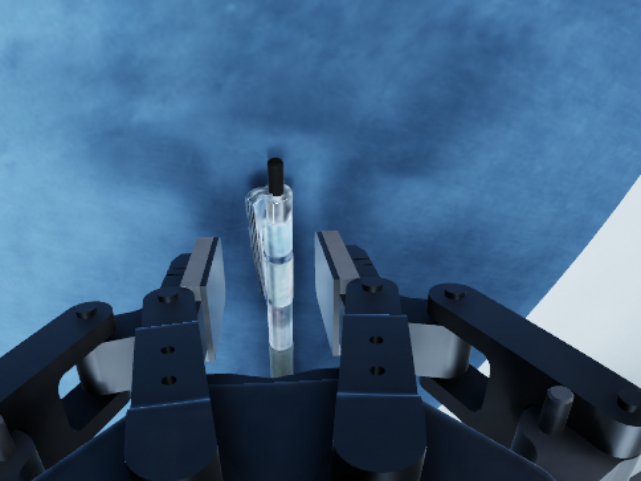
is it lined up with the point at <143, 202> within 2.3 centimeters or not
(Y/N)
N
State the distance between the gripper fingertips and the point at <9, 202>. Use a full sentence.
From the end effector fingertips to the point at <9, 202> it is 9.1 centimeters.
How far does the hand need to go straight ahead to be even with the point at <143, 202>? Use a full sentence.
The forward distance from the fingertips along the gripper's pointing direction to the point at <143, 202> is 1.5 centimeters.
